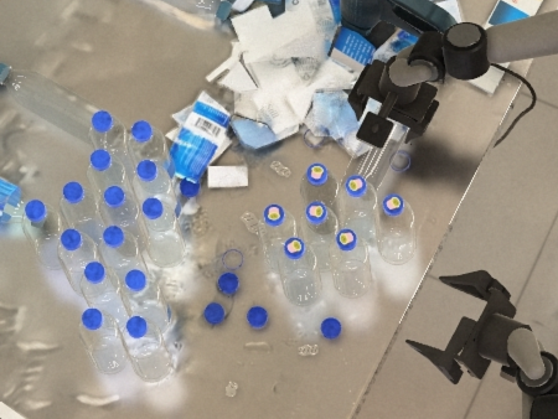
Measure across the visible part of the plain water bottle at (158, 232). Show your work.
Actual size ~ 5.5 cm
Opposite edges: (142, 239), (179, 225)
Size in the image = sqrt((179 - 142)**2 + (239 - 225)**2) = 40 px
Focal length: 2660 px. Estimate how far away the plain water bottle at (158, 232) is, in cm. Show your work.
Distance from the camera = focal length * actual size / size in the image = 2660 * 5.5 / 40 = 365.8 cm
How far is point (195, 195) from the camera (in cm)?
388.8
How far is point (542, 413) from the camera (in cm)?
318.2
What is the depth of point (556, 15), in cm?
366.7
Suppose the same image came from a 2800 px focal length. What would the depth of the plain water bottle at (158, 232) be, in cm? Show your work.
Distance from the camera = focal length * actual size / size in the image = 2800 * 5.5 / 40 = 385.0 cm
